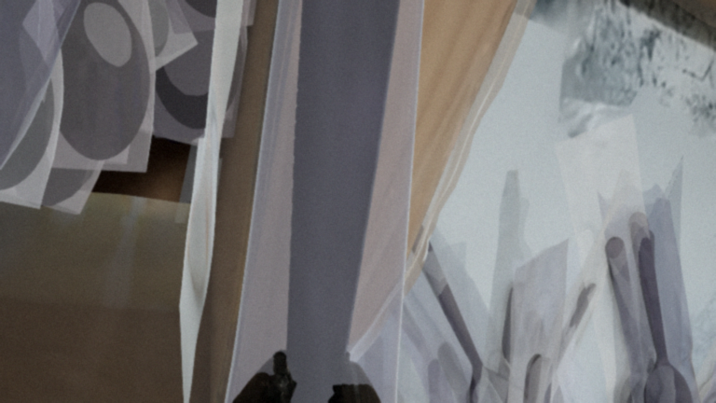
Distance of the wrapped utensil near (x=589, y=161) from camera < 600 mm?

yes

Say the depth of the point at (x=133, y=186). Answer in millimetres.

285 mm

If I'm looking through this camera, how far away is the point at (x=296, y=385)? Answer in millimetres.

81 mm

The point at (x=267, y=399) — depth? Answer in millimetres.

74 mm

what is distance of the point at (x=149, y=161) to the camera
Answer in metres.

0.283 m

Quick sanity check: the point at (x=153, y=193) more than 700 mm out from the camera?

no

